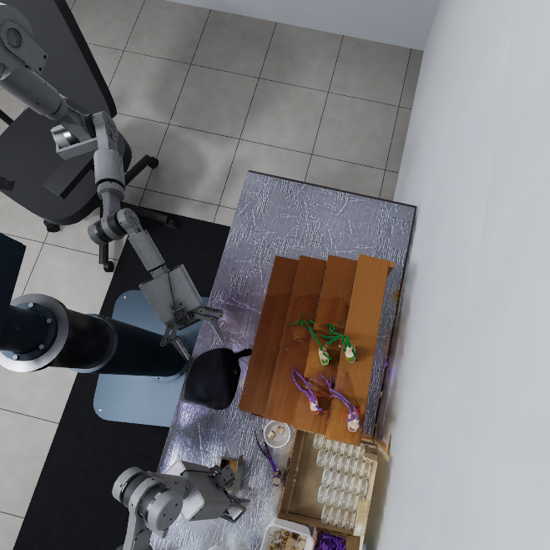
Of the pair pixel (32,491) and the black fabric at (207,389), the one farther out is pixel (32,491).
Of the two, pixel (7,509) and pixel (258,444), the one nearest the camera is pixel (258,444).
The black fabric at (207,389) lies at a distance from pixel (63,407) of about 115cm.
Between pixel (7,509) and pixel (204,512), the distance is 160cm.
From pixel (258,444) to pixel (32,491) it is 135cm.
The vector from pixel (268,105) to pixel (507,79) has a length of 173cm.
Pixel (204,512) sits 63cm from the camera.
